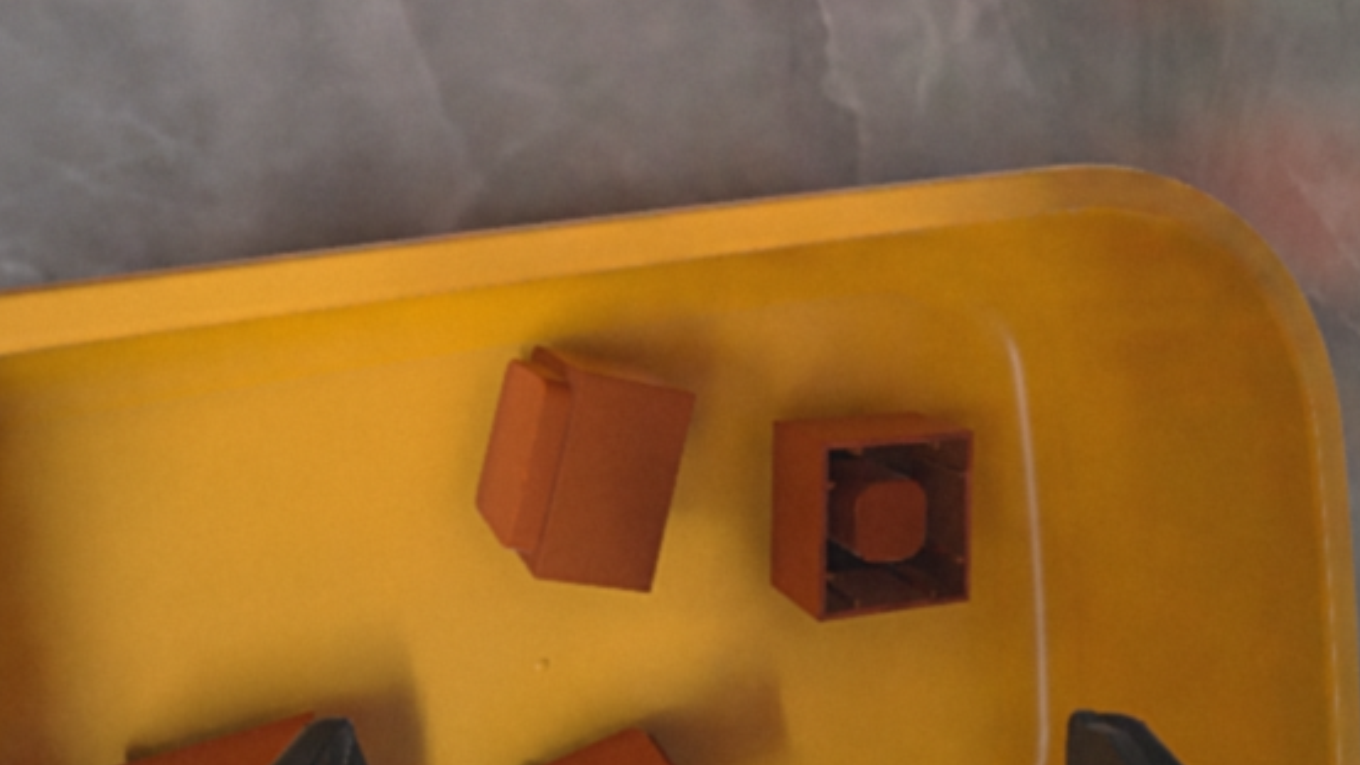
width (the brown toy brick near (879, 507)):
37 millimeters.
